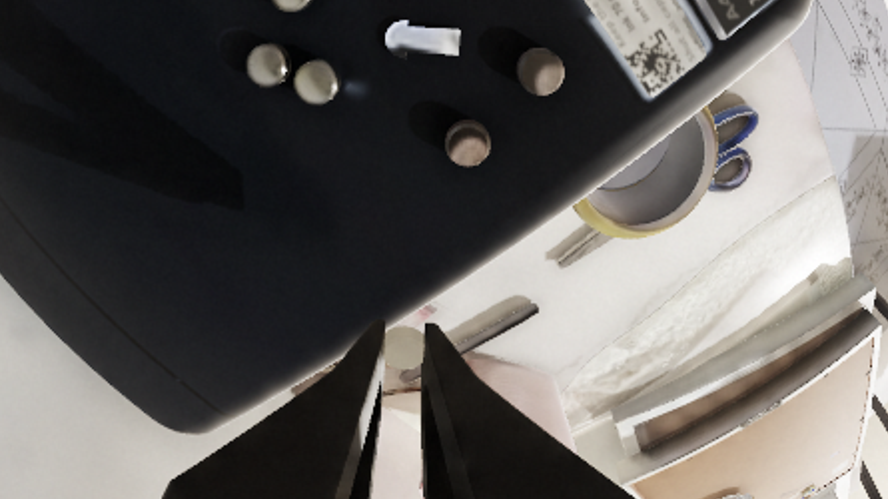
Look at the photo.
distance, fingertips to the blue handled scissors seen at column 729, row 154 = 282 mm.
